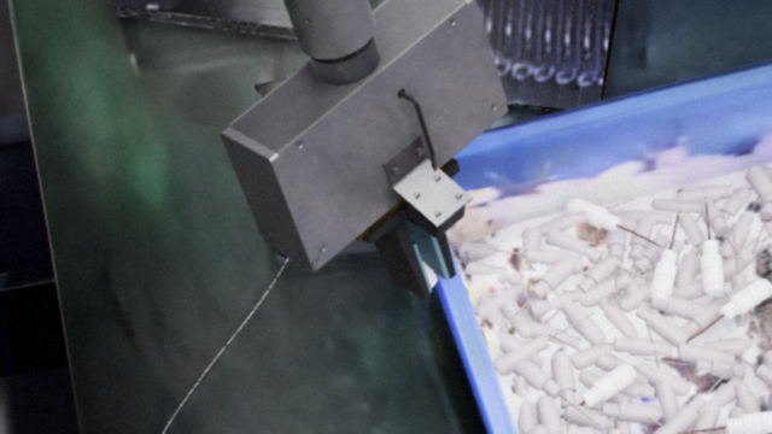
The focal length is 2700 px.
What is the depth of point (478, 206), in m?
1.681
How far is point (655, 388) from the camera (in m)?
1.635
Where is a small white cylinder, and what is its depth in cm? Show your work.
Position in the image: (619, 374)
Endpoints: (579, 404), (633, 368)
Span in the image = √((633 - 579)² + (404 - 368)²) = 65 px
Real span ≈ 3.9 cm
Depth = focal length × real span / span in the image = 2700 × 3.9 / 65 = 162.0 cm
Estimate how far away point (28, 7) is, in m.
1.802
